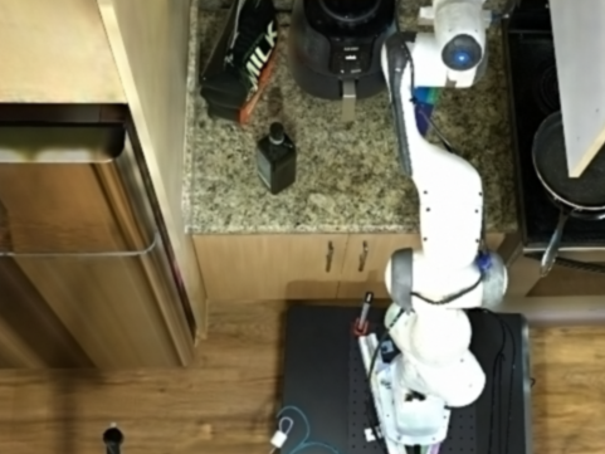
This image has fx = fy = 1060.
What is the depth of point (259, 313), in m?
3.403
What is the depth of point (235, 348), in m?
3.351
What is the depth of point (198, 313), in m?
3.041
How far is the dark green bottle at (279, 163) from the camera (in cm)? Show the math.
True size: about 9.1 cm
Opposite edges: (258, 163), (296, 163)
Apparent size = 296 - 258 = 38 px
Distance from the camera = focal length * true size / apparent size = 1060 * 9.1 / 38 = 253.8 cm
